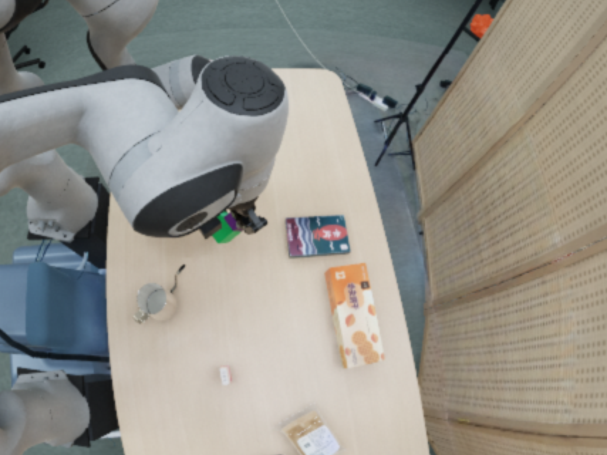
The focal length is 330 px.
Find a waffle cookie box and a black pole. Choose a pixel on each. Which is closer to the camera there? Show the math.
Waffle cookie box: pixel (358, 295), depth ≈ 71.0 cm
Black pole: pixel (445, 51), depth ≈ 117.2 cm
Compare the depths: 71.0 < 117.2
Closer: waffle cookie box
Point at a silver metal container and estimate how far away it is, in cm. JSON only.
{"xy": [157, 307], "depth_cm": 66.2}
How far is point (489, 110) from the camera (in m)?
1.139
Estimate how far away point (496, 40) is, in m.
1.057
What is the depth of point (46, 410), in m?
0.399
